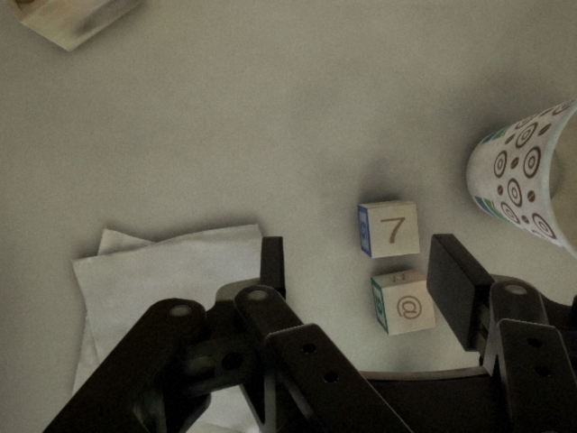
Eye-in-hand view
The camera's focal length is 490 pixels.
The z-distance from the camera to the surface at x=28, y=78 is 11.9 inches.
The Euclidean distance from the surface at x=382, y=275 to the toy cube at x=383, y=234 measures 1.6 inches.
Comparing how far the surface at x=302, y=327 and the surface at x=18, y=23 are from the camera, the farther is the surface at x=18, y=23.
